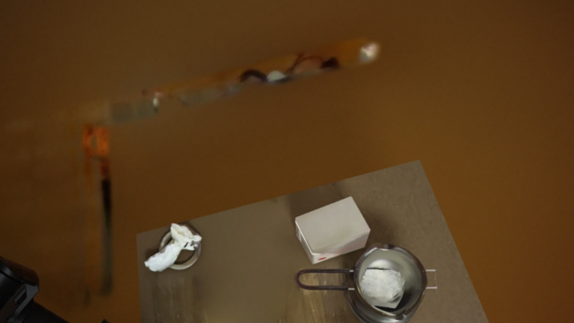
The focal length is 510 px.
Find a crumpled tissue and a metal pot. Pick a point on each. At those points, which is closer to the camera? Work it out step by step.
Crumpled tissue: at (186, 240), depth ≈ 115.7 cm
Metal pot: at (394, 297), depth ≈ 102.3 cm
Depths: 102.3 < 115.7
Closer to the camera: metal pot
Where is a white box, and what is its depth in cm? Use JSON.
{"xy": [321, 244], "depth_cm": 104.4}
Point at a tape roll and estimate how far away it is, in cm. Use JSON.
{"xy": [176, 267], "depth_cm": 115.7}
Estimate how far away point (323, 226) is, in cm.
106.1
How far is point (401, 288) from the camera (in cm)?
103.3
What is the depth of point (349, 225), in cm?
106.0
